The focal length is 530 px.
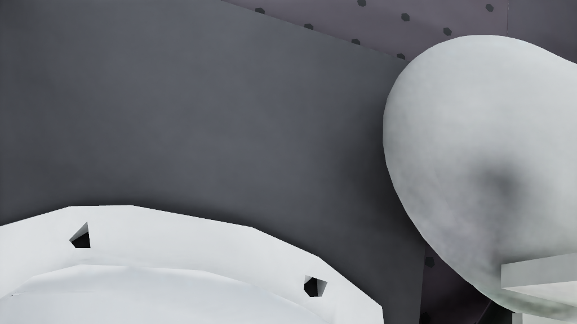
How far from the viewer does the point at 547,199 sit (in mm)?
151

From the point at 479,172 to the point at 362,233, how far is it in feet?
0.216

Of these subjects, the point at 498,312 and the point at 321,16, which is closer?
the point at 498,312

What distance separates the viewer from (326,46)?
227 millimetres

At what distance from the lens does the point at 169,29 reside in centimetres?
20.8

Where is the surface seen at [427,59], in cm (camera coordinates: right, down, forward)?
(4.7, -3.5, 17.9)

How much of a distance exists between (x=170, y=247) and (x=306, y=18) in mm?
141

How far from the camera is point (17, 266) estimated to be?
16.1cm

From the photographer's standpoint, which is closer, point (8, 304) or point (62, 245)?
point (8, 304)

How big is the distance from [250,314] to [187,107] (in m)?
0.099

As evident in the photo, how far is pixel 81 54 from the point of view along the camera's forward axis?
19.5 centimetres

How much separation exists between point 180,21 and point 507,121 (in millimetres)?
129

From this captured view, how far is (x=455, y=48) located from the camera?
0.179 metres

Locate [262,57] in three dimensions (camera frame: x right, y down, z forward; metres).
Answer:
(-0.011, -0.043, 0.216)

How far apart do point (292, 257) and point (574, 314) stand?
0.303 ft

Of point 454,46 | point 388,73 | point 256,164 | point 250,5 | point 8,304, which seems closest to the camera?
point 8,304

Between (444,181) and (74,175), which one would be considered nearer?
(444,181)

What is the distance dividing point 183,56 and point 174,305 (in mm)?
116

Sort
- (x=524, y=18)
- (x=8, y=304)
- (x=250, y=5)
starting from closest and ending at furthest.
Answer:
(x=8, y=304) < (x=250, y=5) < (x=524, y=18)

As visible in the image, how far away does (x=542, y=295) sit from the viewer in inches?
5.88

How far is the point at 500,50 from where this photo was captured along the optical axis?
17.9 centimetres

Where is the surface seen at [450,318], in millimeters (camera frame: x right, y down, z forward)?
(73, 71, 237)

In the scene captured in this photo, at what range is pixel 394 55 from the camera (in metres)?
0.271
